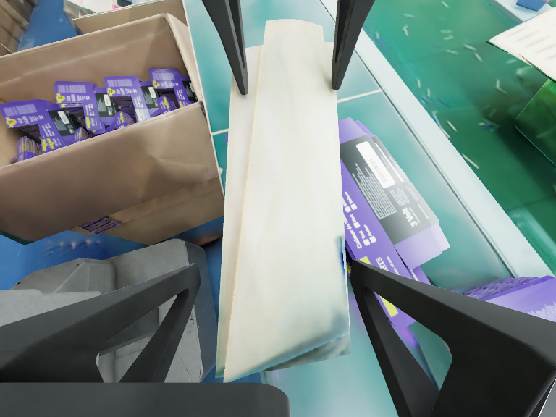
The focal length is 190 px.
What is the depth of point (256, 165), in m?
0.110
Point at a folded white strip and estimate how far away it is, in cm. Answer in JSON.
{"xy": [289, 295], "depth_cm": 8.5}
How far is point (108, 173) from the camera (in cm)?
46.6
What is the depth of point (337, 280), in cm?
9.0
